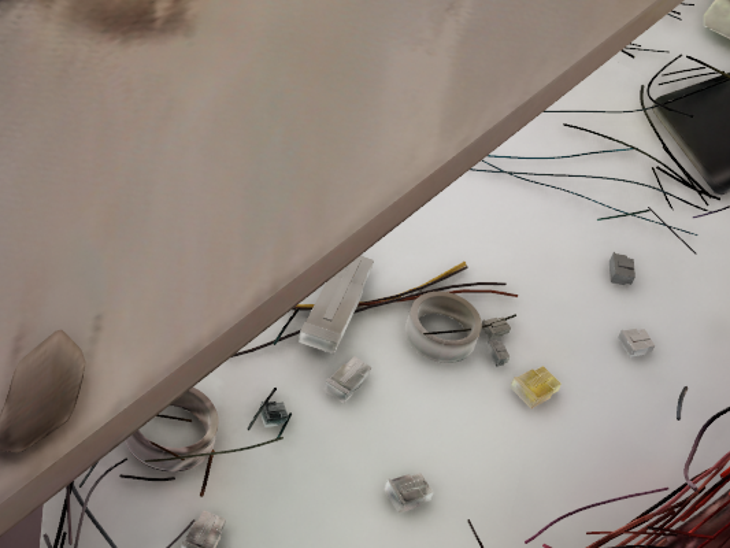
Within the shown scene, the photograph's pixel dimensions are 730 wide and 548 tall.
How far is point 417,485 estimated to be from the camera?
2.938ft

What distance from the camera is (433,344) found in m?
0.967

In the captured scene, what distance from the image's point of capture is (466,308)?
0.993m

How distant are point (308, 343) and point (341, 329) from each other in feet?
0.070

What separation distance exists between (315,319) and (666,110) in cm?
37.2

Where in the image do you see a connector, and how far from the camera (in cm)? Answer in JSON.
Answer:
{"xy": [417, 491], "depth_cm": 89.5}

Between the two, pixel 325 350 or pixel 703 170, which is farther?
pixel 703 170

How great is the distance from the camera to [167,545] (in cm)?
83.7

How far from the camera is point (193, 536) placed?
84.6cm

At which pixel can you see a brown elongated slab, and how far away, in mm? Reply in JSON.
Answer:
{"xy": [32, 389], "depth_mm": 451}

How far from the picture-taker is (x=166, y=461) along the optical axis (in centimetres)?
87.2

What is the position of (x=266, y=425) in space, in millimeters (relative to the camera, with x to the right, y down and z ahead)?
(-56, 86, 913)

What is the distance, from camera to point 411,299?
1.004 m

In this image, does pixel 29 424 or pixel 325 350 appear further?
pixel 325 350

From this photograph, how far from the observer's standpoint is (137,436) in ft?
2.855

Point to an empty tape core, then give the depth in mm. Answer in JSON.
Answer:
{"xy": [470, 318], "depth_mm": 991}

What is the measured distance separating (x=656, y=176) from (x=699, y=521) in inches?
12.15

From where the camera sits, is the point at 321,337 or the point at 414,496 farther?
the point at 321,337

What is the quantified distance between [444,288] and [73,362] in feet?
1.868

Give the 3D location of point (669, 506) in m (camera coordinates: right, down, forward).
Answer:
(0.173, 0.132, 0.912)
